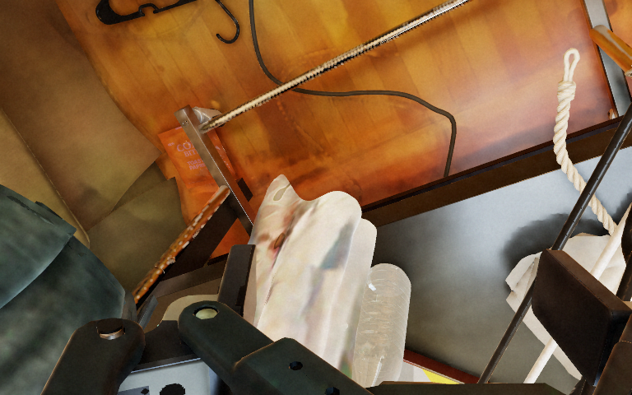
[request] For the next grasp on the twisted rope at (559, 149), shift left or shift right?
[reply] right
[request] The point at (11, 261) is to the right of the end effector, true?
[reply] nope
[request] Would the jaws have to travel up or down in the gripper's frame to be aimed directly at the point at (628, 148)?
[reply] down
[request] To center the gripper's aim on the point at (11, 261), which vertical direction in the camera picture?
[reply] down
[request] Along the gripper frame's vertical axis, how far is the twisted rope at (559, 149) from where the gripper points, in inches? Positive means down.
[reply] 2.0
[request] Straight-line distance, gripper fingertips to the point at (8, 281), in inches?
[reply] 13.2
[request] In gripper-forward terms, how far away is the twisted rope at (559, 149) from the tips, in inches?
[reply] 13.1
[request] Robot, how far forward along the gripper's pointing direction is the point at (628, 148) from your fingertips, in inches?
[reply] 12.8
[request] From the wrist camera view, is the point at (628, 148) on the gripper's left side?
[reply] nope
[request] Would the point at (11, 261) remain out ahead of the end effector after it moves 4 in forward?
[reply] yep
